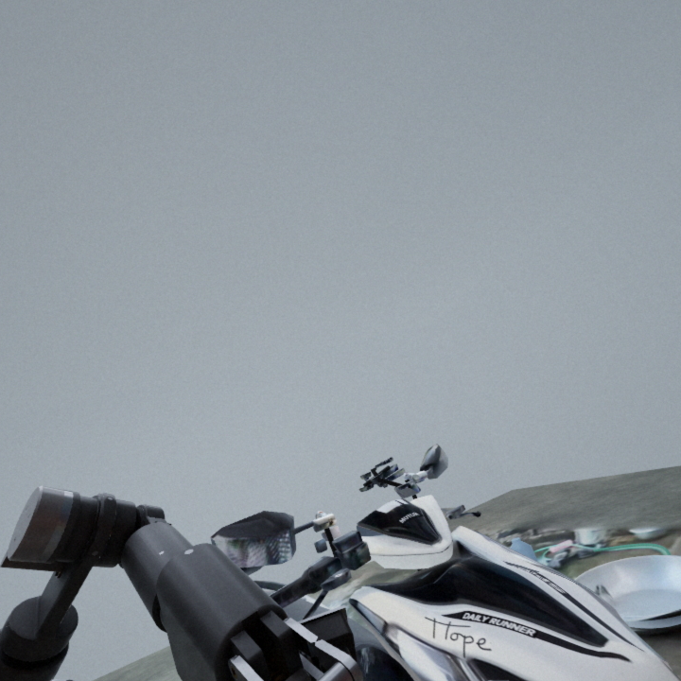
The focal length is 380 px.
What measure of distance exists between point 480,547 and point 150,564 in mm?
649

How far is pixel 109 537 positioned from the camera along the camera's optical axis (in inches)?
10.91

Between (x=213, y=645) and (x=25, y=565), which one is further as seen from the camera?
(x=25, y=565)

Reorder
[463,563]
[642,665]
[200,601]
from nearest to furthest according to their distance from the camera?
[200,601] < [642,665] < [463,563]

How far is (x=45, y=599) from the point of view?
0.925ft

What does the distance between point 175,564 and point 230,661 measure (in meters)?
0.081

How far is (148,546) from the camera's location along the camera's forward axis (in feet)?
0.854

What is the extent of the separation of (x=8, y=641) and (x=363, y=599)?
0.446 meters

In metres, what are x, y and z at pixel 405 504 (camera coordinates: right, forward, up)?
(0.127, 0.704, -0.364)

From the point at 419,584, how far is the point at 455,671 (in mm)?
137

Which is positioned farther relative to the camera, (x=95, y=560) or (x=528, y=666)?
(x=528, y=666)

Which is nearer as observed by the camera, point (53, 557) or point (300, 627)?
point (300, 627)

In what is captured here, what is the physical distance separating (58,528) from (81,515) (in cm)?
1.8

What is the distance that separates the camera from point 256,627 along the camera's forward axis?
0.511 feet

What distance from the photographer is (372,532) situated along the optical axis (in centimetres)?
68.7

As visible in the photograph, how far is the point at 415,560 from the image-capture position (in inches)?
23.49

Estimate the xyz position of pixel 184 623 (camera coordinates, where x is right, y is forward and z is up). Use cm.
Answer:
(-8.0, 16.6, -15.3)

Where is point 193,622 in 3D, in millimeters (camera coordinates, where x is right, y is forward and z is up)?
(-73, 162, -148)

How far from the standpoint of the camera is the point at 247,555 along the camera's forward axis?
54.5 centimetres

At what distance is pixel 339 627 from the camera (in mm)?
177

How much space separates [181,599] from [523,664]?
47.3 cm

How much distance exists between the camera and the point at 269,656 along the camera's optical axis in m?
0.152

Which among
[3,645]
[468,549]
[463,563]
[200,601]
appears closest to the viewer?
[200,601]
